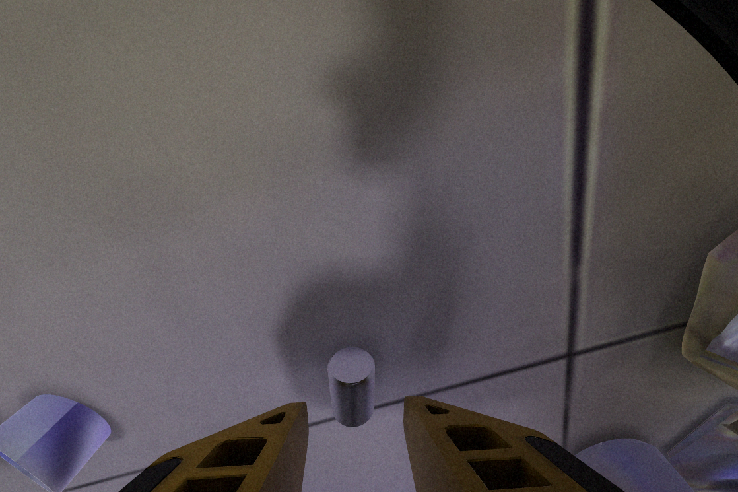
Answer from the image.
To touch the bottle cap at (35,436), the robot must shift its gripper 0.11 meters left, 0.01 meters down and 0.01 meters forward.
To reach the spot at pixel (717,360), the hand has to go right.
The gripper's remaining advance to be level with the spot at pixel (717,360) is 0.02 meters.
